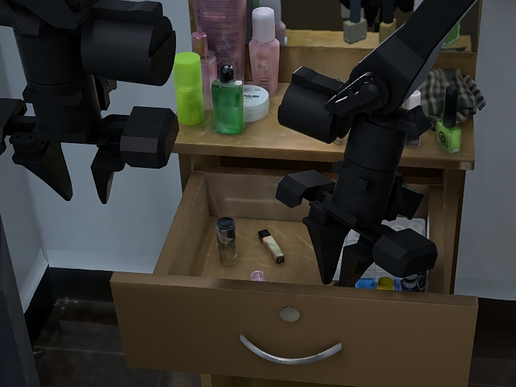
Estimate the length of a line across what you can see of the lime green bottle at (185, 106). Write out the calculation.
Physical size ≈ 3.4 cm
Edge pixels: (176, 108), (203, 105)
Apparent size = √((203 − 176)² + (108 − 105)²) = 27 px
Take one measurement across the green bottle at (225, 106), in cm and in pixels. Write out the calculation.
Physical size ≈ 3.8 cm
Edge pixels: (213, 106), (243, 106)
Apparent size = 243 − 213 = 30 px
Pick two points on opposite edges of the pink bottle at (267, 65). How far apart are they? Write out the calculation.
Physical size ≈ 3.6 cm
Edge pixels: (251, 65), (278, 65)
Apparent size = 278 − 251 = 27 px
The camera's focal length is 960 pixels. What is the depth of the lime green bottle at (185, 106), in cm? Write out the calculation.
Distance = focal length × physical size ÷ apparent size = 960 × 3.4 ÷ 27 = 120.9 cm
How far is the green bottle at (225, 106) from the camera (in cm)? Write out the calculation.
Distance = focal length × physical size ÷ apparent size = 960 × 3.8 ÷ 30 = 121.6 cm
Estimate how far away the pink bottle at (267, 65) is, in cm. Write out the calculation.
Distance = focal length × physical size ÷ apparent size = 960 × 3.6 ÷ 27 = 128.0 cm
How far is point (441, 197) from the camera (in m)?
1.150
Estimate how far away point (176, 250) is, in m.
1.096
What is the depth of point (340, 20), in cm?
123.9
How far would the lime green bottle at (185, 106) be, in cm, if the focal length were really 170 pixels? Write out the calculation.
Distance = focal length × physical size ÷ apparent size = 170 × 3.4 ÷ 27 = 21.4 cm
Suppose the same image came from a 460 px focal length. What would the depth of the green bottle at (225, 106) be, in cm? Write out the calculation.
Distance = focal length × physical size ÷ apparent size = 460 × 3.8 ÷ 30 = 58.3 cm
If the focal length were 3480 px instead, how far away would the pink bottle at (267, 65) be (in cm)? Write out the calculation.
Distance = focal length × physical size ÷ apparent size = 3480 × 3.6 ÷ 27 = 464.0 cm
